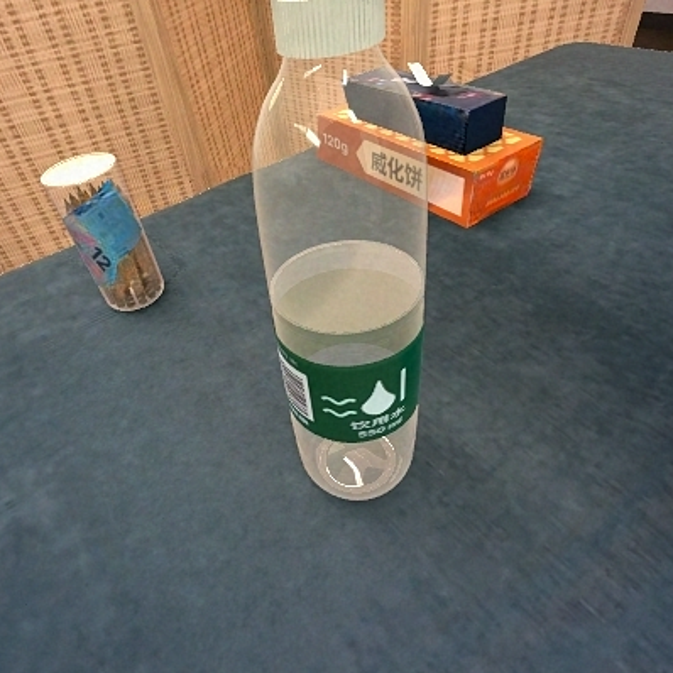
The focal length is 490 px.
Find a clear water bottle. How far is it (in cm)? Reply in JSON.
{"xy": [364, 127], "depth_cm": 13.5}
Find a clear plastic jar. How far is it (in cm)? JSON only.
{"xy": [129, 274], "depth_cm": 39.8}
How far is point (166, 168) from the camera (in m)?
1.061
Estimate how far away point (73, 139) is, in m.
0.969
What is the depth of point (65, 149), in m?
0.976
